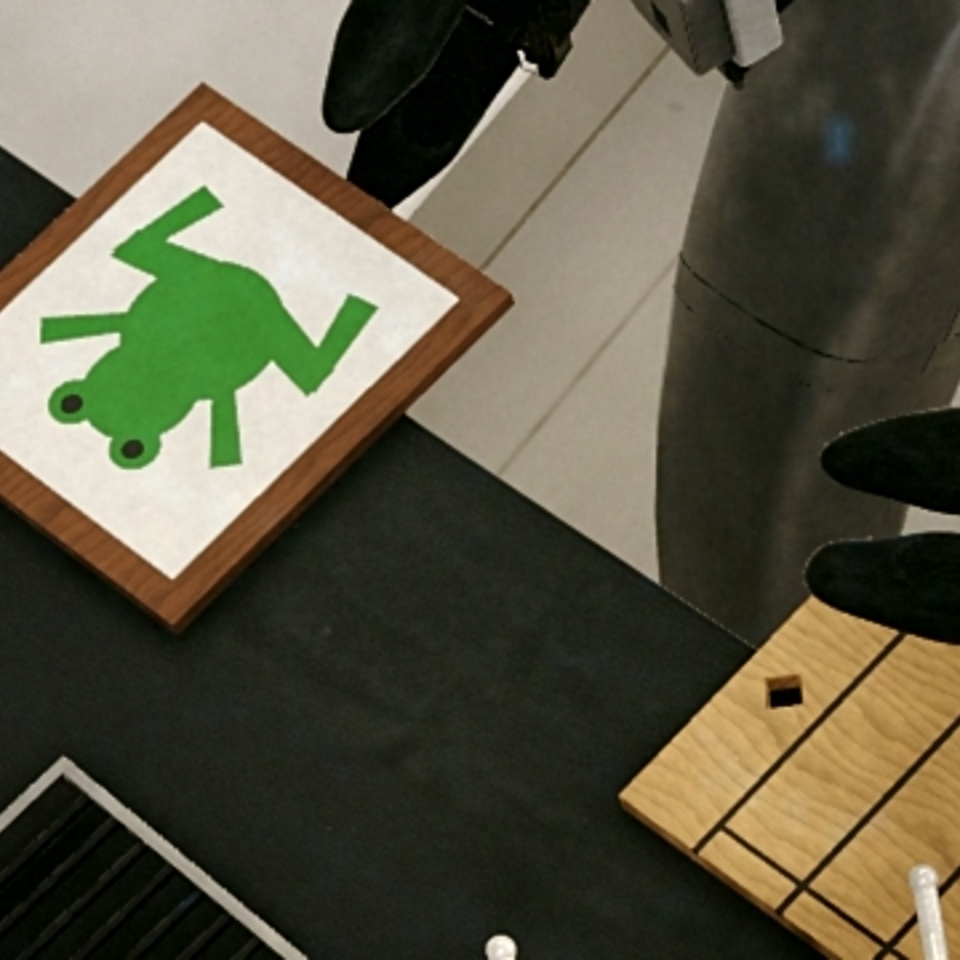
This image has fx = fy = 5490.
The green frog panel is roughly 14 cm across.
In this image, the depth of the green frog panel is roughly 161 cm.
